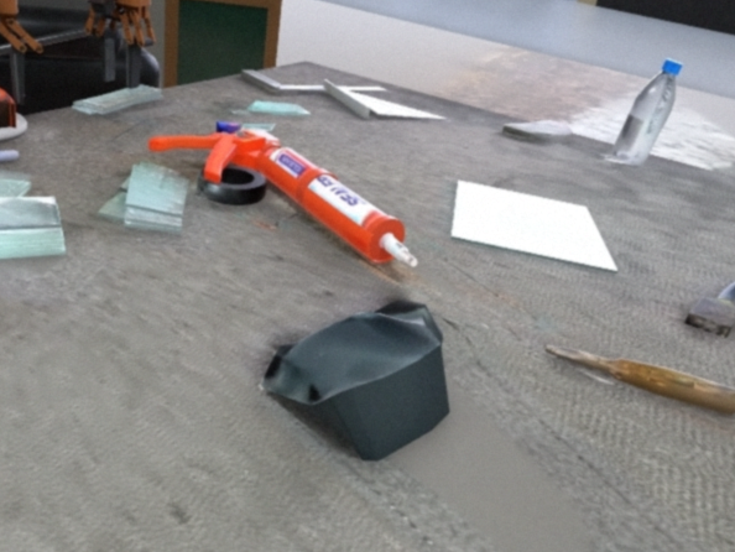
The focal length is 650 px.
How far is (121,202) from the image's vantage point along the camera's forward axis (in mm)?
717

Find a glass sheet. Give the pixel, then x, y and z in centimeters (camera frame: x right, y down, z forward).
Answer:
(474, 213), at (14.3, -8.3, 86.2)

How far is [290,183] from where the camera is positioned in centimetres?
77.9

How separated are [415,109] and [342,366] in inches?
37.06

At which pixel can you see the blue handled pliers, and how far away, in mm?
(717, 316), 691 mm

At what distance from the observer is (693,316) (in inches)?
26.99

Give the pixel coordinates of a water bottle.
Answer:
[657,107]

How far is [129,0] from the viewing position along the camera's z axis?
0.935m

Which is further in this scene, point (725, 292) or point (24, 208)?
point (725, 292)

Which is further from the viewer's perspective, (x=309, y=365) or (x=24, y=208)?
(x=24, y=208)

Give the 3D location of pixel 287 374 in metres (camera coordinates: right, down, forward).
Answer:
(-0.060, 0.074, 0.488)

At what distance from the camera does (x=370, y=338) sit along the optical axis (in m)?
0.488

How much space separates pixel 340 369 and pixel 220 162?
41.0 centimetres

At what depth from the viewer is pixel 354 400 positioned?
42.1 centimetres

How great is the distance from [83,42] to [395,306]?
127.3cm

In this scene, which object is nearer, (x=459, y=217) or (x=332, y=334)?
(x=332, y=334)

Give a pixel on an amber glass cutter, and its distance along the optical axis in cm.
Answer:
(629, 374), 56.7 cm

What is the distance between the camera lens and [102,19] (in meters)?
0.966

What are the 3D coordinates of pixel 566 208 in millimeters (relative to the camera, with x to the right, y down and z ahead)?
(289, -98, 939)

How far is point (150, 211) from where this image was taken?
27.10 inches

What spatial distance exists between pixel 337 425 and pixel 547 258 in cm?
43.3
